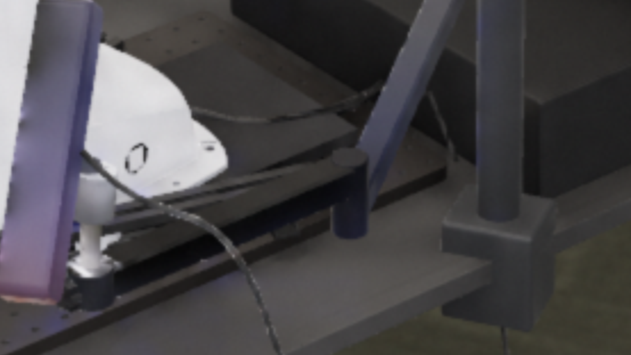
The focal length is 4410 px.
Q1. How far does the camera sit from the spot at pixel <313, 1> in m?
A1. 3.4m

Q2. I'm trying to tell which is farther from the camera, the spot at pixel <322, 194> or the spot at pixel <525, 228>.
A2. The spot at pixel <525, 228>

Q3. Could you check which is nearer to the camera, the spot at pixel <60, 192> or the spot at pixel <529, 310>?
A3. The spot at pixel <60, 192>

